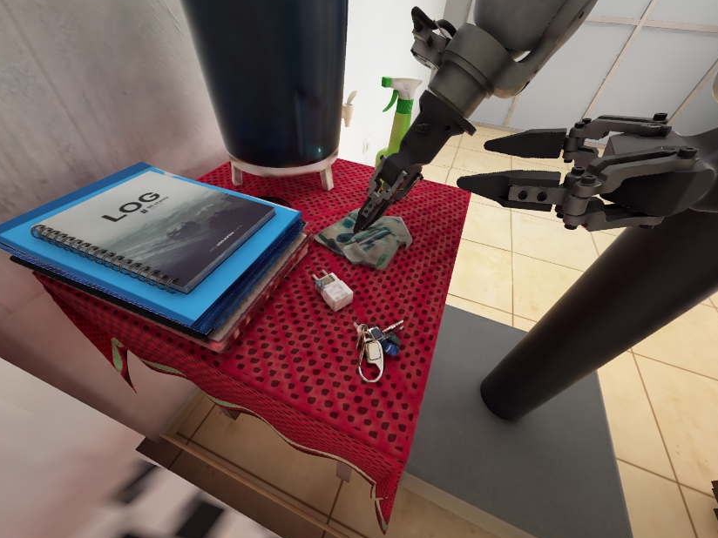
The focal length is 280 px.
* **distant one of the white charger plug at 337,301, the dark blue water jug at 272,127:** the dark blue water jug
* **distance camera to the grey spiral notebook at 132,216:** 35.7 centimeters
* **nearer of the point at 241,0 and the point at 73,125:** the point at 241,0
